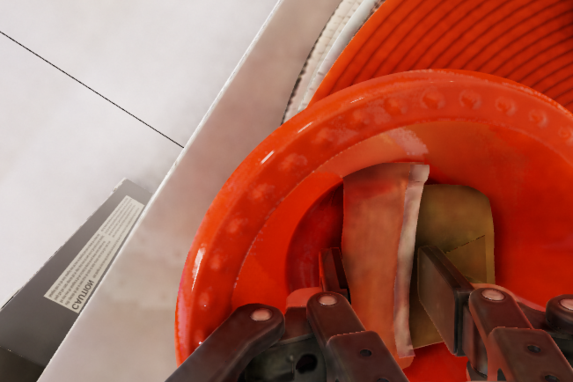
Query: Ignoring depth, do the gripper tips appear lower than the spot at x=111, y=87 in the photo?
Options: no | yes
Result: yes
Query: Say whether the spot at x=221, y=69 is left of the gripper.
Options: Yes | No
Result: Yes
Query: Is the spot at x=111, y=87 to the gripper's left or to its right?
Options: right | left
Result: left
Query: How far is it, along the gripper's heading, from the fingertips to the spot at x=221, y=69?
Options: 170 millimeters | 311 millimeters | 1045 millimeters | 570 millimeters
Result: 311 millimeters
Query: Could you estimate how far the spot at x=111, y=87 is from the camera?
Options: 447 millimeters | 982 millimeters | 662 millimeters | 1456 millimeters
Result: 447 millimeters
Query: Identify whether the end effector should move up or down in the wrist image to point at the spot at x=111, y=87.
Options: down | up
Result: up
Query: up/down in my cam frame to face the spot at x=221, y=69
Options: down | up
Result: up
